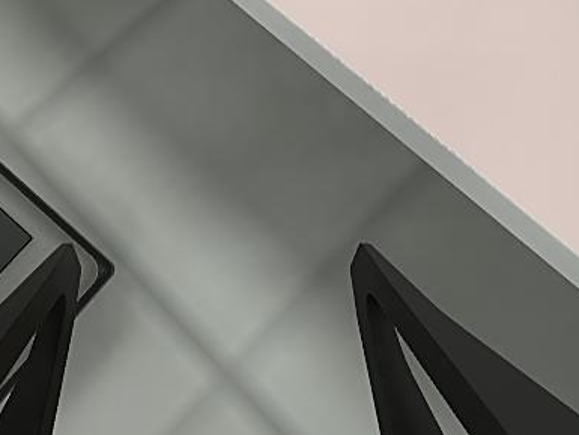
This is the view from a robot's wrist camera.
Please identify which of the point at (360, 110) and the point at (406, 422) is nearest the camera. The point at (406, 422).
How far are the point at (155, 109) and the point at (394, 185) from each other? 636 millimeters.
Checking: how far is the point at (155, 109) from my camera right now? 951 millimeters.
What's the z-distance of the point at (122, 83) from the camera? 940 millimeters.
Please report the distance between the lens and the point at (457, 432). 1013 millimeters.
